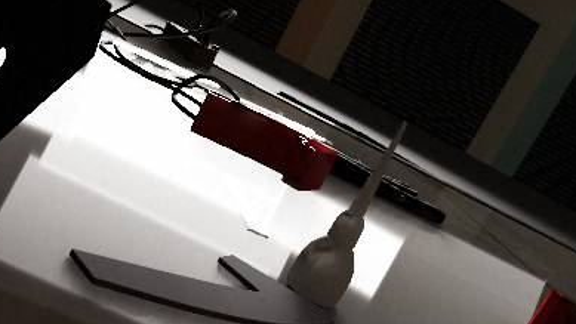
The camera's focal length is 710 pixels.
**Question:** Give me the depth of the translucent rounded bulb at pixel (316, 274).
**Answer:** 38.6 centimeters

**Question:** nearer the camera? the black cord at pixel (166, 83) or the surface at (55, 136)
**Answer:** The surface at (55, 136)

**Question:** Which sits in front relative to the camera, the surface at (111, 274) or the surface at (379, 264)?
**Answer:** The surface at (111, 274)

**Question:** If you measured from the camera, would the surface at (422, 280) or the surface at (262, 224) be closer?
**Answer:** The surface at (262, 224)

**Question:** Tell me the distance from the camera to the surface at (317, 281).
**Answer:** 38.6 centimeters

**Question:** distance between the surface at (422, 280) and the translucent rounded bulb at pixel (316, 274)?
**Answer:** 21.3 centimeters

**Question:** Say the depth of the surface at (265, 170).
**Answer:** 67.5 centimeters

